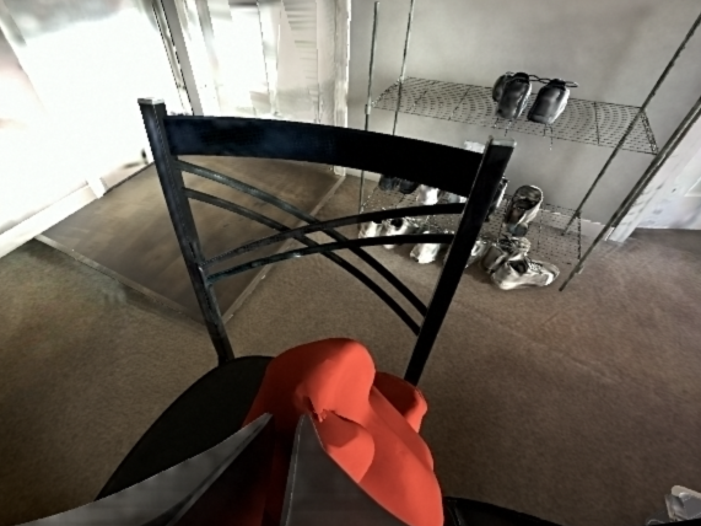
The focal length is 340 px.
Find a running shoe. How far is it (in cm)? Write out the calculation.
Location: (512, 277)
Opposite edges: (493, 273), (557, 268)
Apparent size = √((557 - 493)² + (273 - 268)²) = 64 px
Actual size ≈ 27.2 cm
Distance from the camera = focal length · actual size / apparent size = 340 · 27.2 / 64 = 144.5 cm
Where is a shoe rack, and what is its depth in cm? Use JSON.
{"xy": [695, 107], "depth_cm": 87.1}
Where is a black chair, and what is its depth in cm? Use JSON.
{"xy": [472, 178], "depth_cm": 38.2}
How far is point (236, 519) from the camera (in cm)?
7.0
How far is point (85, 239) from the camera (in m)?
1.678
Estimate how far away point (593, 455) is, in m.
0.961
